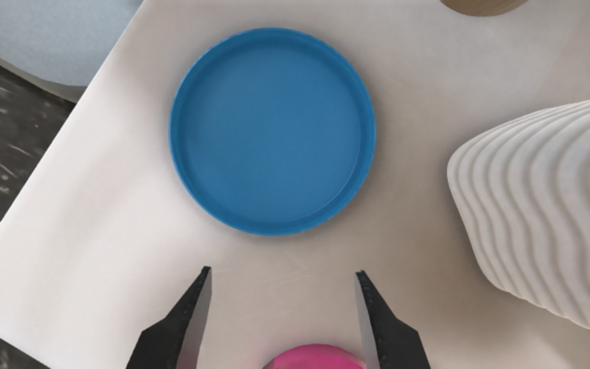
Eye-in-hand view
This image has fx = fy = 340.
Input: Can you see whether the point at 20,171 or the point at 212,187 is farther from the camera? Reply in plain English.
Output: That would be the point at 20,171.
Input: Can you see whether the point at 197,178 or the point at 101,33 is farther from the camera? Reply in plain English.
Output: That would be the point at 101,33.
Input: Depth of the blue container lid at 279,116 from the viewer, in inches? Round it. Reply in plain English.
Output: Around 9 inches.
